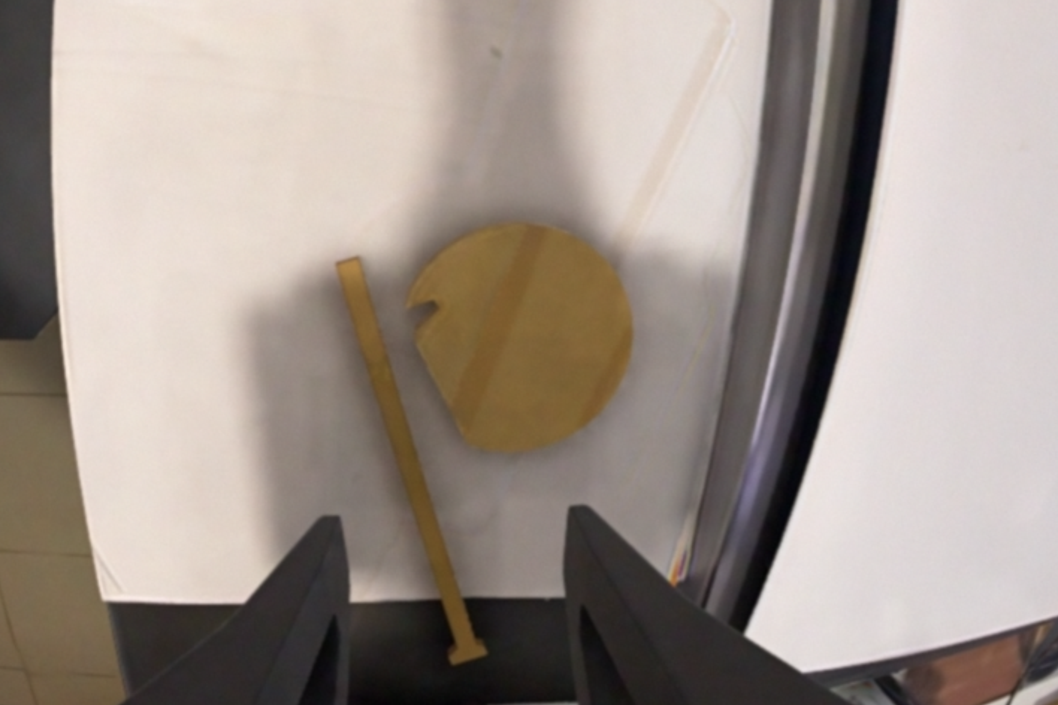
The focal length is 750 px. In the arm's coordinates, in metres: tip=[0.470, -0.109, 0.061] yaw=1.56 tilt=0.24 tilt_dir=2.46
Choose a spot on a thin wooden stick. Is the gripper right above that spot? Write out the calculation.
Thin wooden stick: at (351, 280)
Spot straight below the gripper: (406, 391)
Error right in the image ≈ -0.010 m
Error up in the image ≈ 0.027 m
Image right, in the arm's axes = (cos(yaw), sin(yaw)) = (cos(1.56), sin(1.56)) = (0.011, 1.000)
Image up, in the arm's axes = (-sin(yaw), cos(yaw)) = (-1.000, 0.011)
Move = error right × image right + error up × image up = -0.010 × (0.011, 1.000) + 0.027 × (-1.000, 0.011) = (-0.027, -0.010) m
Goal = tip + move = (0.470, -0.109) + (-0.027, -0.010) = (0.443, -0.119) m
Length of the move = √((-0.027)² + (-0.010)²) = 0.029 m
Lined up (within 0.02 m)? 0.029 ≥ 0.02, so no
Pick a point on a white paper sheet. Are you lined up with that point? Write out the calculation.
White paper sheet: at (949, 424)
Spot straight below the gripper: (406, 391)
Error right in the image ≈ 0.132 m
Error up in the image ≈ -0.012 m
Image right, in the arm's axes = (cos(yaw), sin(yaw)) = (cos(1.56), sin(1.56)) = (0.011, 1.000)
Image up, in the arm's axes = (-sin(yaw), cos(yaw)) = (-1.000, 0.011)
Move = error right × image right + error up × image up = 0.132 × (0.011, 1.000) + (-0.012) × (-1.000, 0.011) = (0.013, 0.132) m
Goal = tip + move = (0.470, -0.109) + (0.013, 0.132) = (0.483, 0.023) m
Length of the move = √(0.013² + 0.132²) = 0.133 m
Lined up (within 0.02 m)? 0.133 ≥ 0.02, so no
